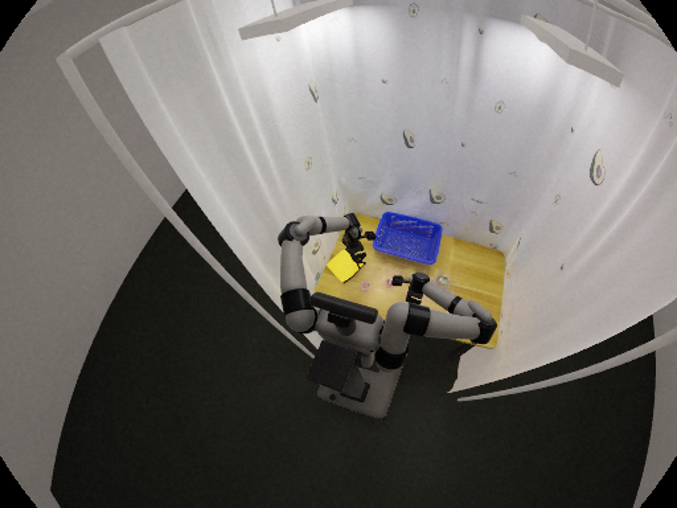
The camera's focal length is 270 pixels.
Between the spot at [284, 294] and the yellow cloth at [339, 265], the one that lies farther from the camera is the yellow cloth at [339, 265].
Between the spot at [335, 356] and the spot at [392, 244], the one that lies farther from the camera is the spot at [392, 244].
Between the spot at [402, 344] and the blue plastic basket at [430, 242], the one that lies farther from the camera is the blue plastic basket at [430, 242].
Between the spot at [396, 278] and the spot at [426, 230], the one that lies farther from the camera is the spot at [426, 230].
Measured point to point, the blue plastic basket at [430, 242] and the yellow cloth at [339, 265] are 519 mm apart.
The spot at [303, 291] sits 745 mm from the camera.
